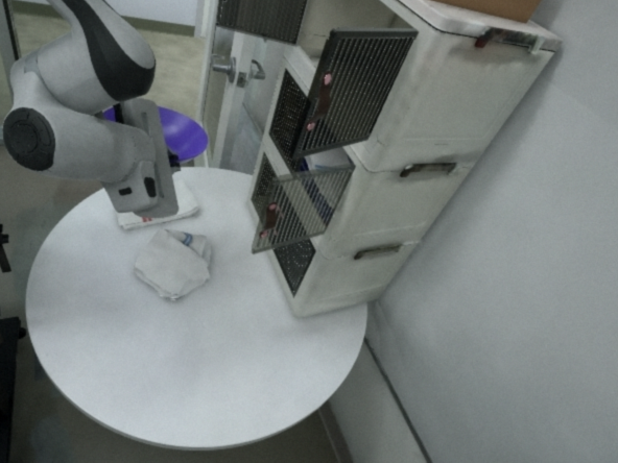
**Question:** I'm trying to tell which is farther from the camera, the white towel at (182,272) or the cabinet tier at (390,216). Format: JSON
**Answer:** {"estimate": "white towel"}

**Question:** Edge to edge, how wide is the white towel at (182,272)? Give it in millimetres. Format: JSON
**Answer:** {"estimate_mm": 180}

**Question:** How far apart are the white towel at (182,272) and the cabinet tier at (390,216) in real space, point to point? Give it in millimetres. Format: JSON
**Answer:** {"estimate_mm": 579}

